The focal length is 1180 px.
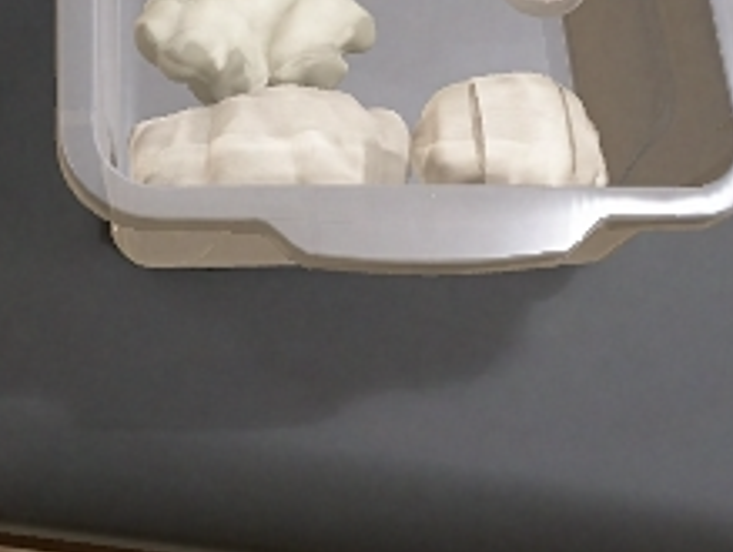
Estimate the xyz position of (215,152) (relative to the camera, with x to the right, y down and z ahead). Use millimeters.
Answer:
(-65, -53, 503)

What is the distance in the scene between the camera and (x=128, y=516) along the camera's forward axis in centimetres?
51.4

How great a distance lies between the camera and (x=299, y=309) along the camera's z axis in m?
0.536

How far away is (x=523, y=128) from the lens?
52.8 centimetres

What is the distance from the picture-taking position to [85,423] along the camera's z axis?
0.501m

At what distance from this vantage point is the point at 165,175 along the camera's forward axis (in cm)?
50.4

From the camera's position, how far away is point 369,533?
0.528 meters

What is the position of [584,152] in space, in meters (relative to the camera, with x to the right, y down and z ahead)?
(0.096, -0.055, 0.536)

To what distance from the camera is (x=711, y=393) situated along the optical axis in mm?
567

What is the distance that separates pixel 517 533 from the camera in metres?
0.536

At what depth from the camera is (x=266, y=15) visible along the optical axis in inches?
21.73

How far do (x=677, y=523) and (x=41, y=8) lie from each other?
0.380 m

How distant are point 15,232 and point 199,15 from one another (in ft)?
0.426

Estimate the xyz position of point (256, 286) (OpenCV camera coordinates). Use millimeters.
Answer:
(-51, 5, 535)

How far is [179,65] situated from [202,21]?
26 mm

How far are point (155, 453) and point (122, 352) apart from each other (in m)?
0.046
